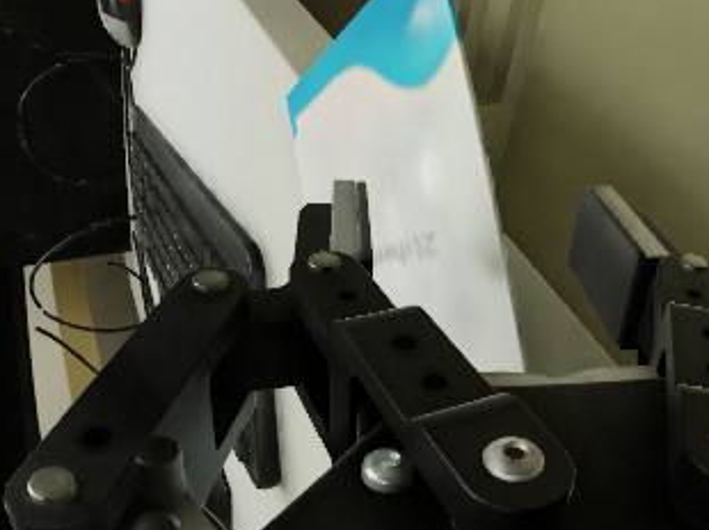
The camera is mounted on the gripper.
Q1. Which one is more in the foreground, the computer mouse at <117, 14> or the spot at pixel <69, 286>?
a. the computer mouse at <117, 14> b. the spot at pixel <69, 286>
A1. a

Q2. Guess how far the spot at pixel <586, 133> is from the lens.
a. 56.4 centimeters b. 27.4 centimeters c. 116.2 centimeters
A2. c

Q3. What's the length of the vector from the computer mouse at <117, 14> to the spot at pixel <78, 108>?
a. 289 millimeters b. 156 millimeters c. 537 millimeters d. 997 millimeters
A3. a

